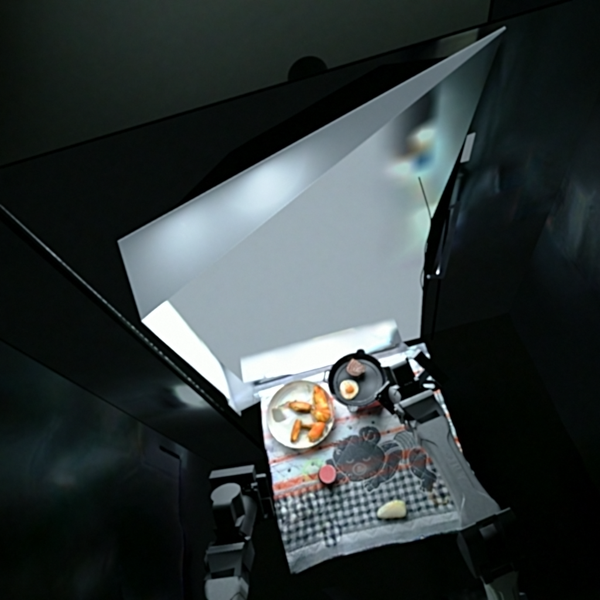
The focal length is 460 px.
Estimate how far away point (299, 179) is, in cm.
80.7
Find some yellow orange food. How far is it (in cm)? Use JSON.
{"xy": [321, 402], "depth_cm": 130.1}
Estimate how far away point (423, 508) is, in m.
1.146
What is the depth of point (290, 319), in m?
1.339
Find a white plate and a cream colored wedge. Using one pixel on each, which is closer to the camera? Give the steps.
White plate: pixel (279, 408), depth ≈ 133.7 cm
Cream colored wedge: pixel (395, 507), depth ≈ 114.5 cm
Compare the depths: 114.5 < 133.7
Answer: cream colored wedge
